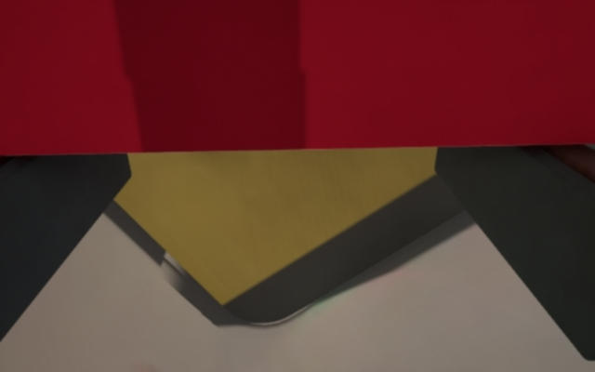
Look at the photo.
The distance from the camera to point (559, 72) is 5.7 centimetres.
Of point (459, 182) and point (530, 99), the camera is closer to point (530, 99).
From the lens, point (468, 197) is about 8.4 centimetres away.
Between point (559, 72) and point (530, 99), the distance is 0.5 centimetres.
